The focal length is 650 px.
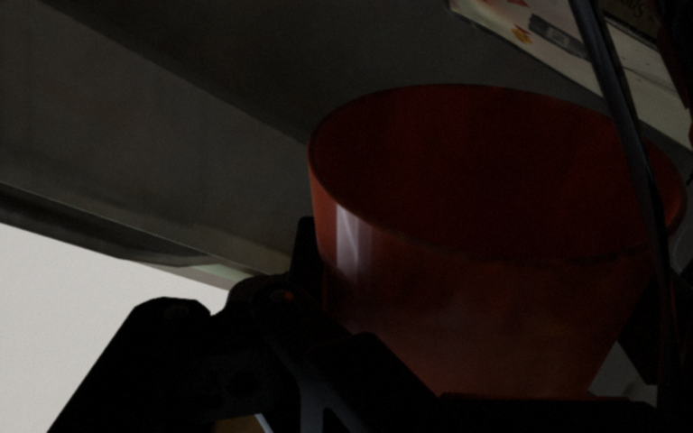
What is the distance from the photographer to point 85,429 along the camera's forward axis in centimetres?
8.5

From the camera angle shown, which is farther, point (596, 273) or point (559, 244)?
point (559, 244)

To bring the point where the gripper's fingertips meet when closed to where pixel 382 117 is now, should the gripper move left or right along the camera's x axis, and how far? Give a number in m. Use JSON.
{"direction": "left", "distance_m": 0.020}

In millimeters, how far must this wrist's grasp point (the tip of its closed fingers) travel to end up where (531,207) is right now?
23

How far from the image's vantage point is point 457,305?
0.111 meters

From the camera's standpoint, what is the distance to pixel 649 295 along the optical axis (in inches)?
5.36

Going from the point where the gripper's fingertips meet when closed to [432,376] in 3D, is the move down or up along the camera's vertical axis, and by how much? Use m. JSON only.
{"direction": "down", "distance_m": 0.023}

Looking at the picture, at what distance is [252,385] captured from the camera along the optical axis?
0.116m

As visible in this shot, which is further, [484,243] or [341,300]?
[484,243]

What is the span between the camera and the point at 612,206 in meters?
0.153

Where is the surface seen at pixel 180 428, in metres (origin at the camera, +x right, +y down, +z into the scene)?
(-0.030, 0.039, 0.118)

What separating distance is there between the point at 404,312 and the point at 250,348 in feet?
0.093

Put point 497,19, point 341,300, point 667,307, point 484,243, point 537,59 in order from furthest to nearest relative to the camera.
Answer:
1. point 537,59
2. point 497,19
3. point 484,243
4. point 341,300
5. point 667,307

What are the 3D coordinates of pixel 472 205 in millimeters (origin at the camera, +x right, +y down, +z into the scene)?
(35, -3, 180)

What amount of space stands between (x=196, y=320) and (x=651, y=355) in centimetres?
9.3

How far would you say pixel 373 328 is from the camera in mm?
126

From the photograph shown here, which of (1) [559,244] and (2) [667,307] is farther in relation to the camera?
(1) [559,244]

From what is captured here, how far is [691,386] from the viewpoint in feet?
0.298

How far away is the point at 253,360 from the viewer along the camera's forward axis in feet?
0.376

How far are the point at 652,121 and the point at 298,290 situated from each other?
0.235 meters

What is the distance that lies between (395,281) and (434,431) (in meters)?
0.037

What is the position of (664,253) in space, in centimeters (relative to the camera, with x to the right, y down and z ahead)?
(3.0, 0.4, 6.2)

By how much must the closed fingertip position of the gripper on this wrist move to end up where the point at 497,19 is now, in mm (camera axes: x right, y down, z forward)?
(40, -97, 124)

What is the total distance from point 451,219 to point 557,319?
0.239 ft

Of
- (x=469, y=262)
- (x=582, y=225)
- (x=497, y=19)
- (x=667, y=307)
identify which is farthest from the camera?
(x=497, y=19)

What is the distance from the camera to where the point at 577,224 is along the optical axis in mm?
164

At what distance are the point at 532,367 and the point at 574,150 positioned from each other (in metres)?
0.064
